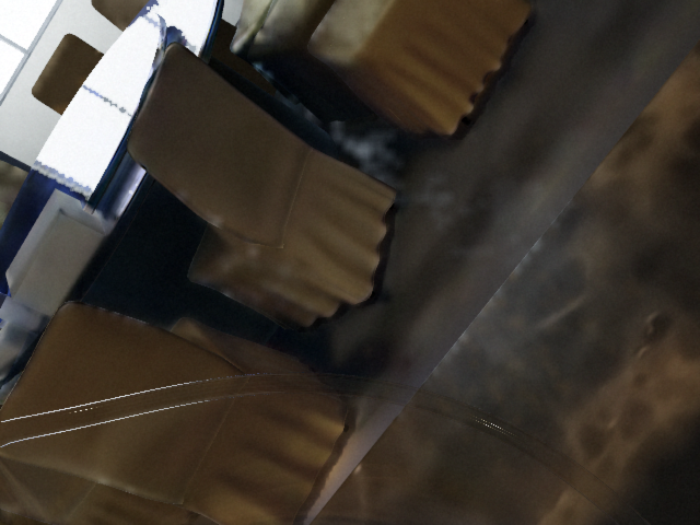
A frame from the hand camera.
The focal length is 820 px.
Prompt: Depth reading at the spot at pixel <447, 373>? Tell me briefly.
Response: Estimated at 51.8 cm.

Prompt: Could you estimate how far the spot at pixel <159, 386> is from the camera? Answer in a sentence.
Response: I'd say 197.1 cm.

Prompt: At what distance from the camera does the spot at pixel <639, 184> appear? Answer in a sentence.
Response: I'd estimate 46.4 cm.

